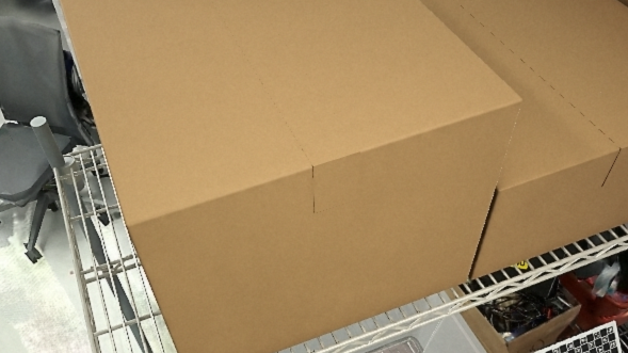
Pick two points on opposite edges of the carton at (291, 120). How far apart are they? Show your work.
Actual size ≈ 39.7 cm
Endpoints: (114, 186), (474, 53)
Apparent size = √((474 − 114)² + (186 − 53)²) = 384 px
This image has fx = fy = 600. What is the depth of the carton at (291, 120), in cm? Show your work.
Depth = focal length × actual size ÷ apparent size = 600 × 39.7 ÷ 384 = 62.0 cm
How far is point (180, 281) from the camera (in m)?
0.606
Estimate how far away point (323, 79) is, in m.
0.630
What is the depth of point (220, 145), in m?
0.579
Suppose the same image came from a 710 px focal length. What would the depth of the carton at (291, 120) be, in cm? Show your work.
Depth = focal length × actual size ÷ apparent size = 710 × 39.7 ÷ 384 = 73.4 cm
